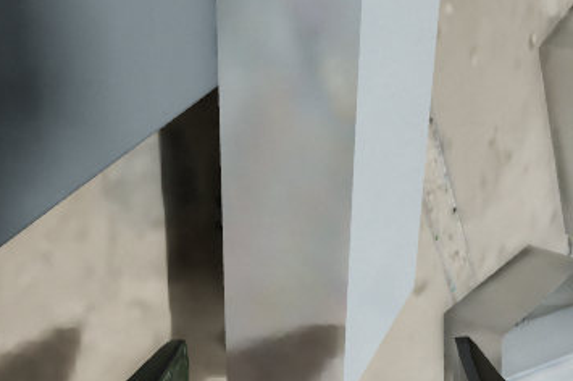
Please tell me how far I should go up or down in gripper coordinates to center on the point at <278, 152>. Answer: 59 mm up.
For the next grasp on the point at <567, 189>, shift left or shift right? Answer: Right.
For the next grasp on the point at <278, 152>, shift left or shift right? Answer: Left.
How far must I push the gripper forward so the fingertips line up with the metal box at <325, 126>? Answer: 49 mm.
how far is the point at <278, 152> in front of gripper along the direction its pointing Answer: 54 mm.
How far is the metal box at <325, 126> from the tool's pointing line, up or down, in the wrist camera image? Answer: 69 mm up.
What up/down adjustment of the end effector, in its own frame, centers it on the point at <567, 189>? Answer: 34 mm down.
